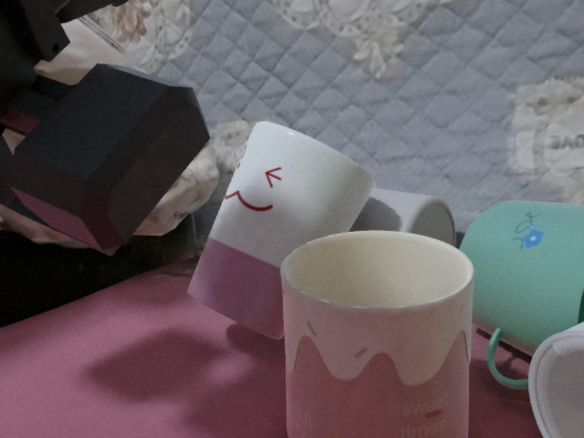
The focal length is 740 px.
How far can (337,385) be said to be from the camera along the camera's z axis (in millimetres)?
297

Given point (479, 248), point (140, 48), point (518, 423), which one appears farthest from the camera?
point (140, 48)

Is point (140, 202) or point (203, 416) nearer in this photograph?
point (140, 202)

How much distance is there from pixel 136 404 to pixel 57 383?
0.054m

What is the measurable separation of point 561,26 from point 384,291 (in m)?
0.255

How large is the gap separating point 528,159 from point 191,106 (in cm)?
31.8

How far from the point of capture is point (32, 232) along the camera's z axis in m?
0.521

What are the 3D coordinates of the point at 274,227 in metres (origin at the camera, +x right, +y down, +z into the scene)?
(-0.010, 0.005, 0.402)

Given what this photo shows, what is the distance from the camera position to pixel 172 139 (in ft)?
0.818

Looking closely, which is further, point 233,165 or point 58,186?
point 233,165

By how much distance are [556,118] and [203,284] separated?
265 mm

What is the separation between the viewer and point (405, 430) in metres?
0.298

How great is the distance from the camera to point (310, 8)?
620 mm

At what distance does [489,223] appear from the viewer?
1.329 ft

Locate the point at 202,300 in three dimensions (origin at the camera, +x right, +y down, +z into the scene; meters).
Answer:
(-0.050, 0.045, 0.410)

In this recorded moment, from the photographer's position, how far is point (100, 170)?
0.231m

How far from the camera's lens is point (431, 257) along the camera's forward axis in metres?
0.344
